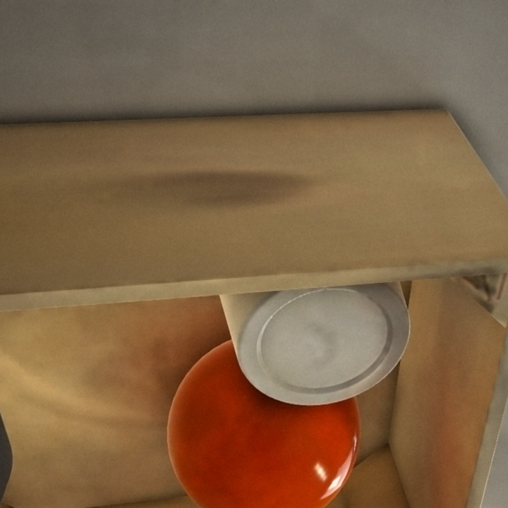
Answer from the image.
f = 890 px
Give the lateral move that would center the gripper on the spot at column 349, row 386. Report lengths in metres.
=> right by 0.008m
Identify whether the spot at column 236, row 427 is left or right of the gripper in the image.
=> left
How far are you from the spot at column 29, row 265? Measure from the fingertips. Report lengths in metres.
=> 0.088m
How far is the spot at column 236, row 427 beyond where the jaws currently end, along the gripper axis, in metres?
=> 0.078m
